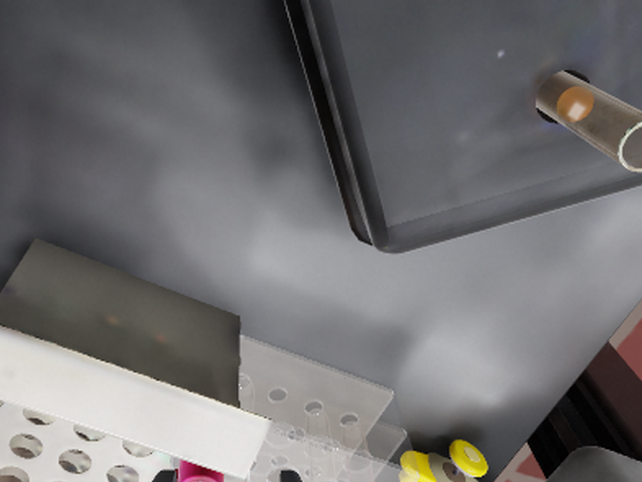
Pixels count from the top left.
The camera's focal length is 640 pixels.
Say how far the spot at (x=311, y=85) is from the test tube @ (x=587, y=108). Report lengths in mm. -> About 93 mm, straight-line.
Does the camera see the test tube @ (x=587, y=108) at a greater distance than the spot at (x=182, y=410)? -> no
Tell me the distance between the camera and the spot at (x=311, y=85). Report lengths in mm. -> Close to 218 mm.
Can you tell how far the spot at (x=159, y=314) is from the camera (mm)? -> I'd estimate 259 mm.
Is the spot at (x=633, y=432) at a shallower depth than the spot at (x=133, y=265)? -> no
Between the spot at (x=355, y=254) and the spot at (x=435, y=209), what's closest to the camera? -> The spot at (x=435, y=209) is closer.
